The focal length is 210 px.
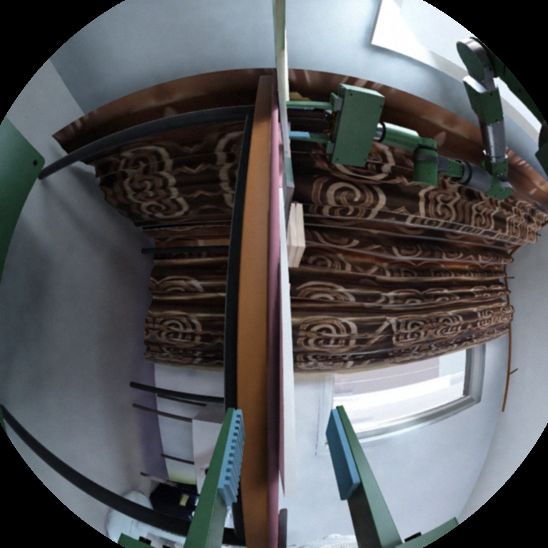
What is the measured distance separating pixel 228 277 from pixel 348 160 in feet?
1.07

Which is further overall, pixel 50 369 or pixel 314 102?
pixel 50 369

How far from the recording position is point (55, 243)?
415mm

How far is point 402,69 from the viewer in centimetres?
33.2

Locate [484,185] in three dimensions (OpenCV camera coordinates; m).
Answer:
(0.498, -0.211, 0.302)

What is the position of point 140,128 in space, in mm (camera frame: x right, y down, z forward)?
(-258, -281, 293)

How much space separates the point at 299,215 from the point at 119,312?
0.84 meters

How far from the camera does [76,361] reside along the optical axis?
18.69 inches

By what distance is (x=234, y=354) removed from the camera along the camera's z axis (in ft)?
0.61

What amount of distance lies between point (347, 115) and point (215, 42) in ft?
1.41

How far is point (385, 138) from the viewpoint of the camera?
0.30 metres

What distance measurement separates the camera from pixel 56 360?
381 mm

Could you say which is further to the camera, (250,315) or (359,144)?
(359,144)

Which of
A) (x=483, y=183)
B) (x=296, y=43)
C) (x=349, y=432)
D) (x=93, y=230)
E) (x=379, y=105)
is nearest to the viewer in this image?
(x=349, y=432)

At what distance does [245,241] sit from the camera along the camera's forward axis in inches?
6.49

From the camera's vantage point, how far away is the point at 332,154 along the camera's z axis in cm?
35.6

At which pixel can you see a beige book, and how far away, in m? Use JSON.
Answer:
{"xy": [292, 257], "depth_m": 0.706}

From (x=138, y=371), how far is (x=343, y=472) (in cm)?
113.8
